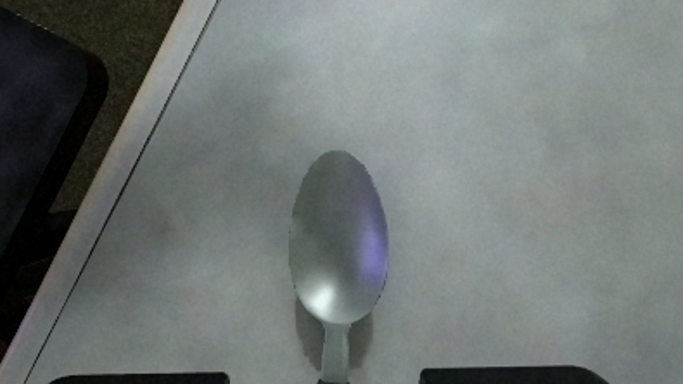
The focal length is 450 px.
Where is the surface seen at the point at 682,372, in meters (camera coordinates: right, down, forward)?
(0.133, 0.070, 0.179)

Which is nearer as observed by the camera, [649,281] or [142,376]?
[142,376]

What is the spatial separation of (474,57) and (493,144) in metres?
0.04

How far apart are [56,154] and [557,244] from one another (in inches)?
8.87

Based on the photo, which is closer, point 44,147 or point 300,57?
point 300,57

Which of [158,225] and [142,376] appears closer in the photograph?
[142,376]

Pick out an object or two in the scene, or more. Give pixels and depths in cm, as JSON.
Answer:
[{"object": "silver utensil", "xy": [348, 258], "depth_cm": 14.5}]

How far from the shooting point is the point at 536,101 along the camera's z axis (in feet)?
0.58

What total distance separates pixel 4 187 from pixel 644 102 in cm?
28.0

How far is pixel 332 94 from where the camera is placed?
0.18 meters

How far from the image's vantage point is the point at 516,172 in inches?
7.01

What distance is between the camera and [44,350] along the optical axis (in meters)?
0.19

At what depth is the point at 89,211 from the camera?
0.607 ft

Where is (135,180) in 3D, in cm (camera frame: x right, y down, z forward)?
(-8.3, -0.5, 18.4)

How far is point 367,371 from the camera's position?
0.18 metres

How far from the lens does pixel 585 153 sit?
0.580 ft

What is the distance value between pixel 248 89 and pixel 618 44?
14.7 centimetres

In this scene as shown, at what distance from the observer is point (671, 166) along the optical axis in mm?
176
